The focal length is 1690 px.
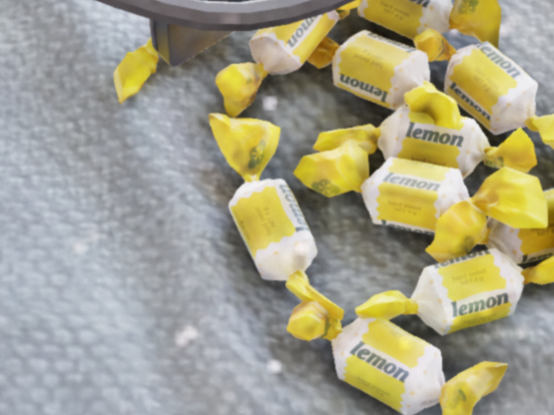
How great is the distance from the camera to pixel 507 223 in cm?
38.7

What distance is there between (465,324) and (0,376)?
106 mm

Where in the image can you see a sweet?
(252, 144)

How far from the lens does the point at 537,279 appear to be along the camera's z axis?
0.388 meters

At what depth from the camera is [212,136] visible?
1.364 ft

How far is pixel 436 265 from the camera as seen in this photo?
386mm

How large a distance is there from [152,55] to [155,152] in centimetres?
2.6

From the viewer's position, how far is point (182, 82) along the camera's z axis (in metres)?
0.423

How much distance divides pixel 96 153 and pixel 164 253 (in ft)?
0.110

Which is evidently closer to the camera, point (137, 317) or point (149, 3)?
point (149, 3)

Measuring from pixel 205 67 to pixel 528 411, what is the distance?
12.0cm

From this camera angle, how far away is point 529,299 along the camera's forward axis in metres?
0.391

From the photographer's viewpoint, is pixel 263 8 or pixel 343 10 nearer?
pixel 263 8

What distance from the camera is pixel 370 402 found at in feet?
1.258

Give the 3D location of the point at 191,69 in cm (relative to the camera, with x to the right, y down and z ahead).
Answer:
(-2.2, -3.5, 42.6)

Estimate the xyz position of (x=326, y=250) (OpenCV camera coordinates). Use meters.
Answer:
(0.012, 0.010, 0.403)

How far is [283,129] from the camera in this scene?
0.420m

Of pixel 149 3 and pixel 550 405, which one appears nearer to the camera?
pixel 149 3
